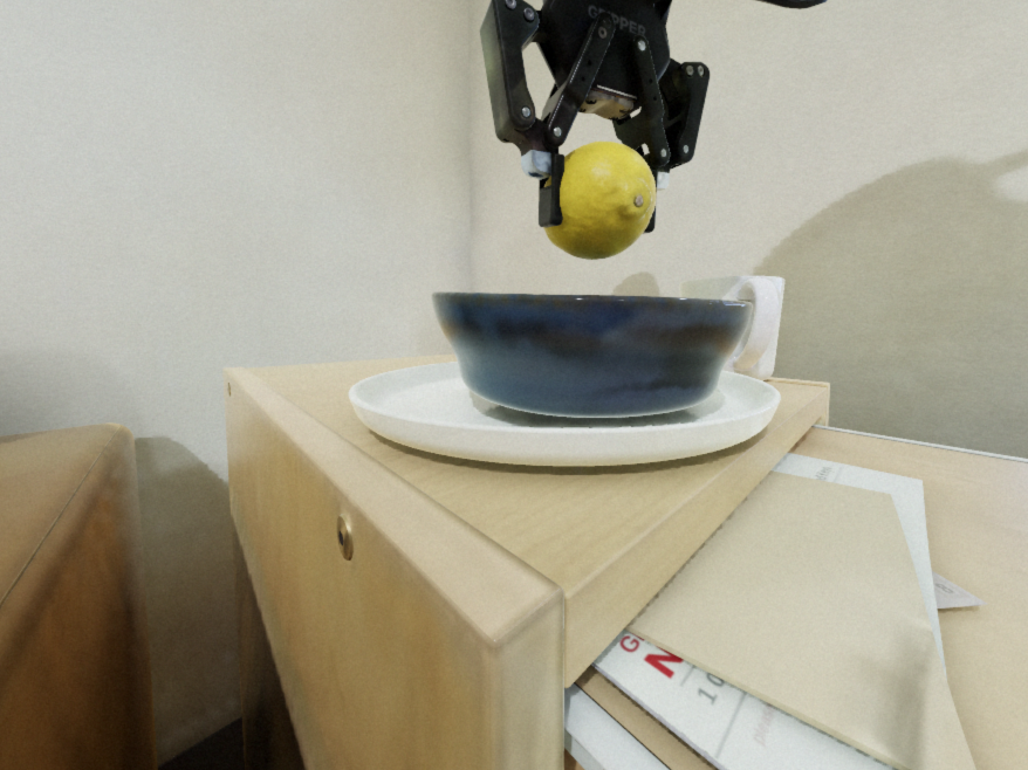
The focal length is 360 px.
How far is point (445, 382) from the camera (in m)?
0.310
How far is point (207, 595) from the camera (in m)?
0.586
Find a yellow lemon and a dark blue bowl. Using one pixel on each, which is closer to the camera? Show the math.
Yellow lemon: at (611, 178), depth ≈ 19.0 cm
Dark blue bowl: at (610, 359), depth ≈ 14.6 cm
Depths: 14.6 < 19.0
Answer: dark blue bowl
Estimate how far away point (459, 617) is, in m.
0.072
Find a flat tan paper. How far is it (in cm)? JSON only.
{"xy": [840, 607], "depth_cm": 10.7}
